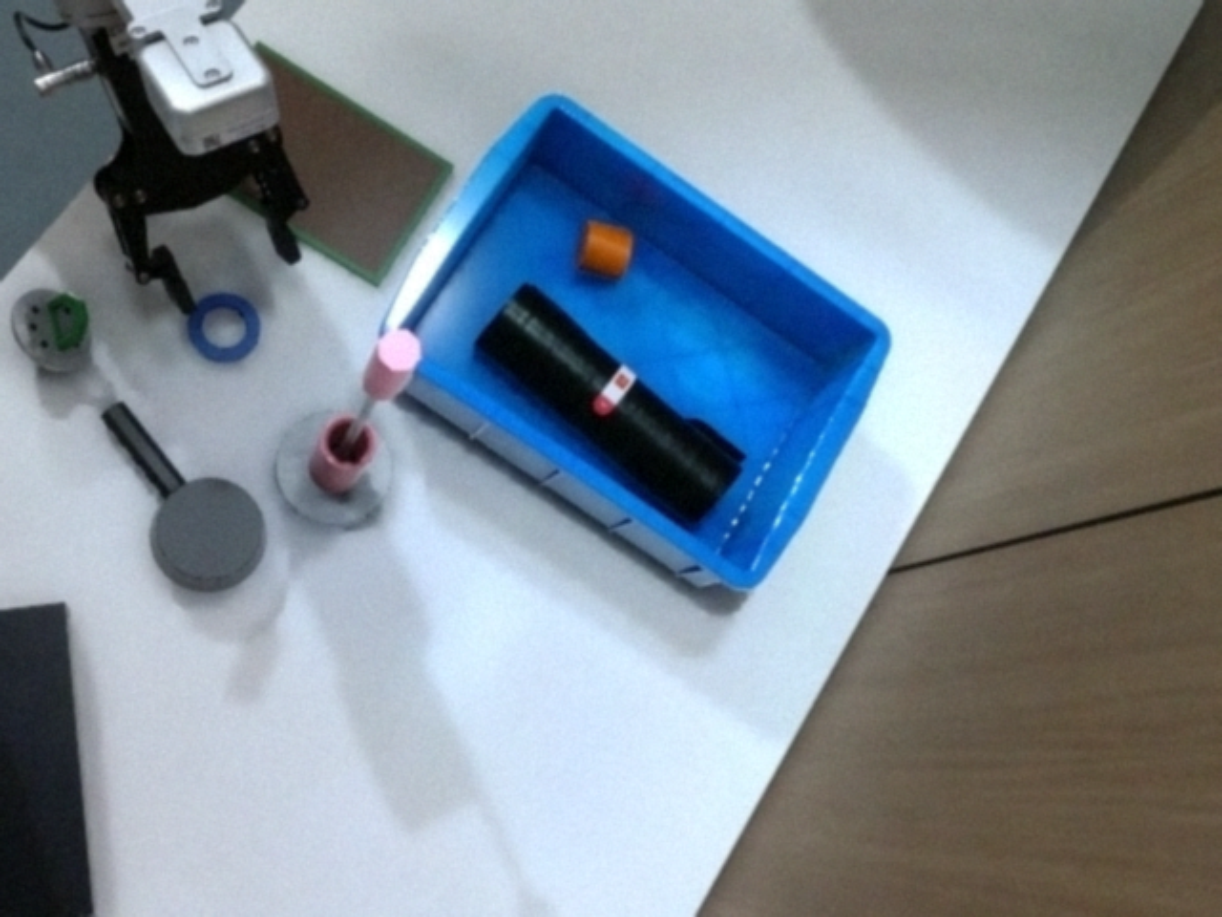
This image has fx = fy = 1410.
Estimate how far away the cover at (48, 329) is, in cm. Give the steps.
Real span: about 3.8 cm
Opposite edges: (11, 329), (89, 329)
Span in pixels = 89 - 11 = 78 px
Depth = focal length * real span / span in pixels = 1410 * 3.8 / 78 = 68.7 cm
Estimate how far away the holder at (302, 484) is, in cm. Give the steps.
Real span: about 6.2 cm
Opposite edges: (274, 469), (392, 469)
Span in pixels = 392 - 274 = 118 px
Depth = focal length * real span / span in pixels = 1410 * 6.2 / 118 = 74.1 cm
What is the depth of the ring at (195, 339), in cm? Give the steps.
Real span: about 3.7 cm
Opposite edges: (187, 327), (259, 327)
Span in pixels = 259 - 187 = 72 px
Depth = focal length * real span / span in pixels = 1410 * 3.7 / 72 = 72.5 cm
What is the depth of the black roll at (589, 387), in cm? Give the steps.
Real span: about 16.0 cm
Opposite edges: (496, 313), (723, 495)
Span in pixels = sqrt((723 - 496)^2 + (495 - 313)^2) = 291 px
Depth = focal length * real span / span in pixels = 1410 * 16.0 / 291 = 77.5 cm
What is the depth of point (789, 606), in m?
0.83
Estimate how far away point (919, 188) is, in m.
0.91
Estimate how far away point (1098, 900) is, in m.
0.49
